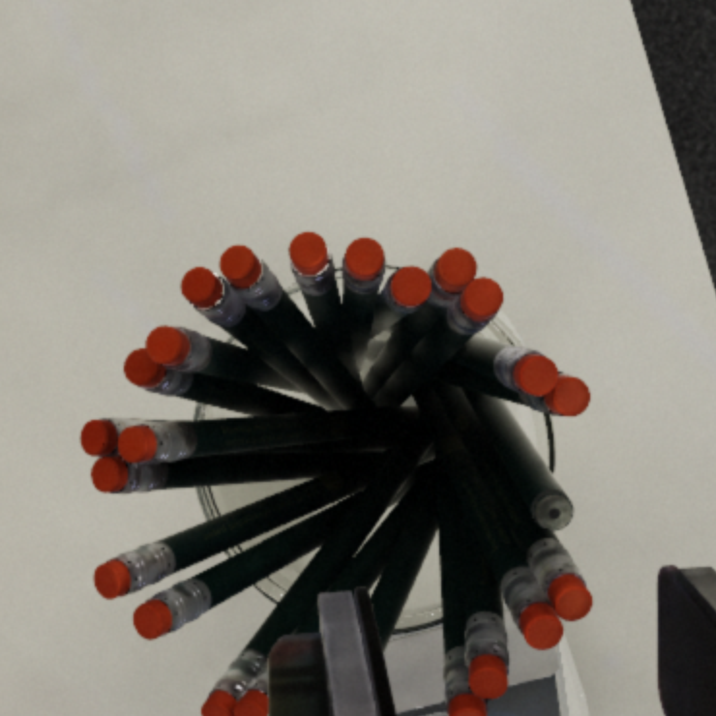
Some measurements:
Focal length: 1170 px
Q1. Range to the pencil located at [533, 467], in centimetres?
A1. 22.8 centimeters

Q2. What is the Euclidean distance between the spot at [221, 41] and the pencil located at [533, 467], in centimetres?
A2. 22.0 centimeters

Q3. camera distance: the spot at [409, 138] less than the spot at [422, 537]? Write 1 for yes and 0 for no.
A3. 0

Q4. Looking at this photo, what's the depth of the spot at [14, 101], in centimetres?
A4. 40.2 centimeters

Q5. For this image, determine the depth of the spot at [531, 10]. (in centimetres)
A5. 37.3 centimeters

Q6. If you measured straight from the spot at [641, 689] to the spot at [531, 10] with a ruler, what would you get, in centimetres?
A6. 22.2 centimeters

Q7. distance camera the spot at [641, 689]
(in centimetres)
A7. 38.8 centimeters

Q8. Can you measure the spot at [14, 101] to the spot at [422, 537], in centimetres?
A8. 22.9 centimeters

